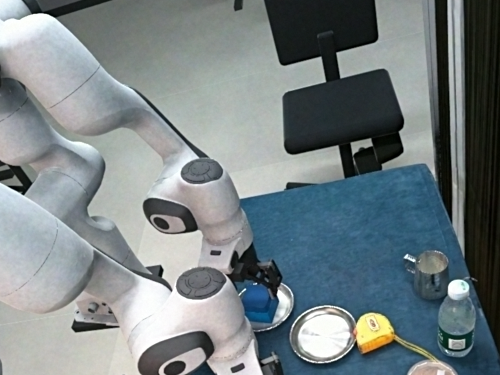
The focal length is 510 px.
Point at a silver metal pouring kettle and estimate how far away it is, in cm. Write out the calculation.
Pixel: (433, 287)
Edges: (424, 252), (431, 299)
Size in pixels = √((431 − 424)² + (299 − 252)²) = 48 px
Actual size ≈ 9.6 cm
Depth = focal length × actual size / size in pixels = 510 × 9.6 / 48 = 102.0 cm
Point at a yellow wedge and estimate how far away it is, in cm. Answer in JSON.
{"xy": [374, 330], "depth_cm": 98.8}
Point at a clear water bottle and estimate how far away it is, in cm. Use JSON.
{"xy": [449, 343], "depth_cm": 91.1}
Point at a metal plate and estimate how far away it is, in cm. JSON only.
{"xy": [336, 339], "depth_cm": 103.7}
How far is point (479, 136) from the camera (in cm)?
107.6
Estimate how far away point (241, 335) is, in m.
0.776
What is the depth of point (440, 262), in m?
1.040
